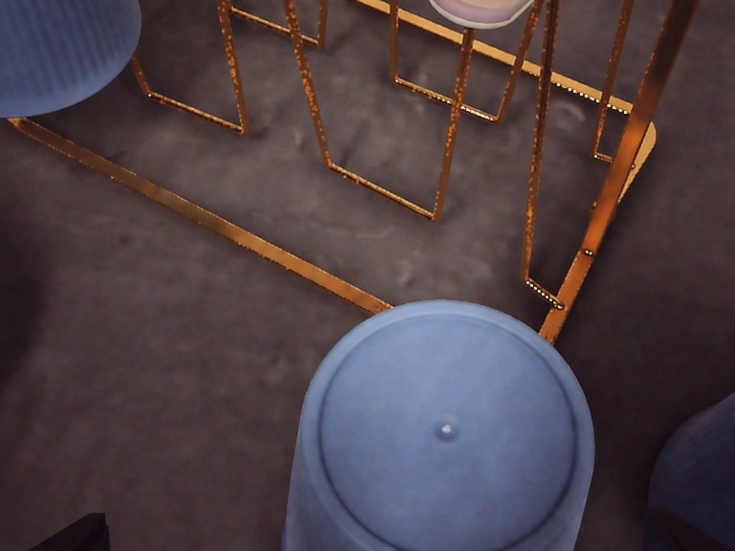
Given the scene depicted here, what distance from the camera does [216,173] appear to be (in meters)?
0.331

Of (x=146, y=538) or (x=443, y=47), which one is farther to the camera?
(x=443, y=47)

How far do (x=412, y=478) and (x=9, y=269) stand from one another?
0.206m

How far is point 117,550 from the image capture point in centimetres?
26.2

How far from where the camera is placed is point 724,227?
31.7 centimetres

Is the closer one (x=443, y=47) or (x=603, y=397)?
(x=603, y=397)

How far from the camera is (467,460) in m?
0.164

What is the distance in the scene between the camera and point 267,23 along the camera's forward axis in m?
0.359

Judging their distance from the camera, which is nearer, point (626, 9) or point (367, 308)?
point (626, 9)

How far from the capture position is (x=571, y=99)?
1.140 ft

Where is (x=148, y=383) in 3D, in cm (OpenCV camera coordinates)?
(-7.3, 3.6, 28.9)

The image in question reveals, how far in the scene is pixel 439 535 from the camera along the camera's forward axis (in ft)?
0.517

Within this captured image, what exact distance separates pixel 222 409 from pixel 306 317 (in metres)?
0.043

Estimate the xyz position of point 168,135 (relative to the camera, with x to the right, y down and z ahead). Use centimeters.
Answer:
(-7.8, -5.5, 34.1)

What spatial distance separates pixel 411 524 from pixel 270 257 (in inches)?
6.47

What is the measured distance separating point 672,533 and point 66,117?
0.976 feet

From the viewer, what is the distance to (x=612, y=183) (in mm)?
269
